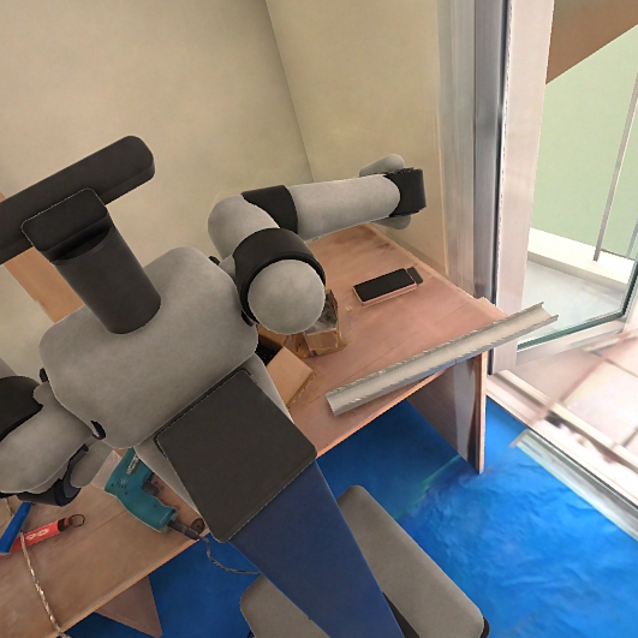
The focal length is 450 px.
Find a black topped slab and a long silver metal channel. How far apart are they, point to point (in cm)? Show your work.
Black topped slab: pixel (375, 290), depth ≈ 121.6 cm
Long silver metal channel: pixel (534, 321), depth ≈ 106.0 cm
Offset across the image ≈ 35.2 cm
Depth offset = 121.6 - 106.0 = 15.6 cm
Total distance = sqrt(offset across the image^2 + depth offset^2) = sqrt(35.2^2 + 15.6^2) = 38.5 cm
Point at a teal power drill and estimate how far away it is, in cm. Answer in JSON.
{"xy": [141, 505], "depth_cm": 90.8}
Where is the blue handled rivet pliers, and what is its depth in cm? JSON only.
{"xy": [15, 525], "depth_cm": 94.6}
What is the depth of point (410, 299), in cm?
119.1
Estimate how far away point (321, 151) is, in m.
1.580
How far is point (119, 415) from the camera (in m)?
0.437
